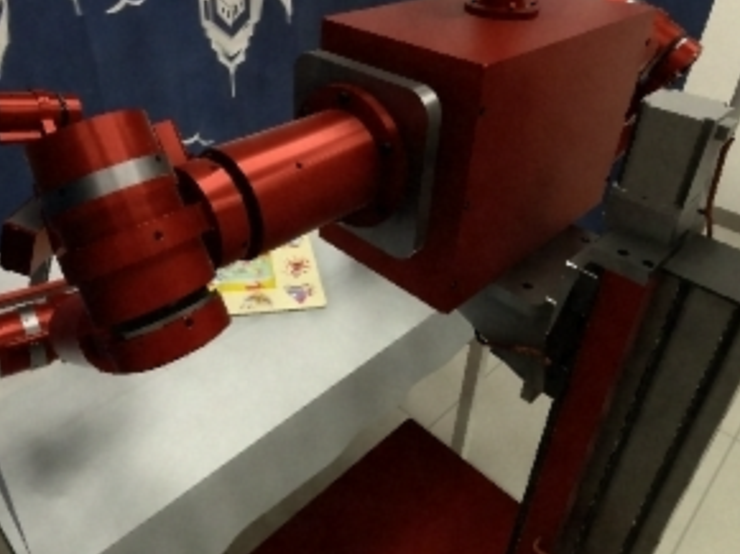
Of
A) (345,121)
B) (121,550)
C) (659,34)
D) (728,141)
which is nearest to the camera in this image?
(345,121)

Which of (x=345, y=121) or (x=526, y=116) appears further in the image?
(x=526, y=116)

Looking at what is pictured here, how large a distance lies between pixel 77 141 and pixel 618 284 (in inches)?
16.27

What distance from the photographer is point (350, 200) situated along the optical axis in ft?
1.430

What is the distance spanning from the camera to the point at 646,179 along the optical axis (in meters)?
0.489

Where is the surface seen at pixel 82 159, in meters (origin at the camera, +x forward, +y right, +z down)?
(0.315, -0.157, -0.067)

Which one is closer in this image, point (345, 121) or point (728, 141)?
point (345, 121)

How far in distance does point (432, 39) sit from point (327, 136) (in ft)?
0.392

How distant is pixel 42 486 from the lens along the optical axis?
69.2 cm

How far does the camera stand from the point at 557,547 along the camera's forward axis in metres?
0.744

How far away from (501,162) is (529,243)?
5.83 inches

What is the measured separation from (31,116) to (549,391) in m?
0.636

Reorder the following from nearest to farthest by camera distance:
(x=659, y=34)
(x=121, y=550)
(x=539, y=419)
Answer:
(x=121, y=550)
(x=659, y=34)
(x=539, y=419)

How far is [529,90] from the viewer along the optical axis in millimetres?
464

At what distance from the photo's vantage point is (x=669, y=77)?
0.788m

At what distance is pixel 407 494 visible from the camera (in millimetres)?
1274

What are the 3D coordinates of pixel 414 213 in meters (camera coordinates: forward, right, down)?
(0.454, 0.033, -0.053)

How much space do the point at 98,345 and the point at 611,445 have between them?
0.481 metres

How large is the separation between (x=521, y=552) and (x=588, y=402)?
0.260 meters

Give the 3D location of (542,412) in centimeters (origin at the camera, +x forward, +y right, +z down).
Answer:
(180.9, 48.8, 36.3)

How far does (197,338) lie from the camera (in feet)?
1.140

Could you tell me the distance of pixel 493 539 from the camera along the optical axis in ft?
3.985
